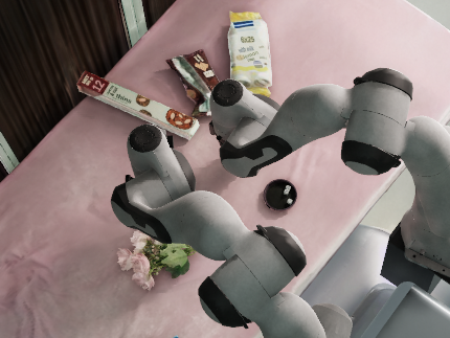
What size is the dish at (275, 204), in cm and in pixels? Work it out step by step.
True span ≈ 8.2 cm
Opposite edges: (263, 195), (296, 195)
Span in the image = 296 - 263 = 33 px
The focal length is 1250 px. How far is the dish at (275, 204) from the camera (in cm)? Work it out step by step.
Distance = focal length · true span / span in the image = 1250 · 8.2 / 33 = 310.6 cm
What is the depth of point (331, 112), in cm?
246.4
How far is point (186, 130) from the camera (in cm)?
309.0
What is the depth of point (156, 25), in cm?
323.1
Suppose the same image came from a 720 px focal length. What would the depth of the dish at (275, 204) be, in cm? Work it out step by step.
Distance = focal length · true span / span in the image = 720 · 8.2 / 33 = 178.9 cm
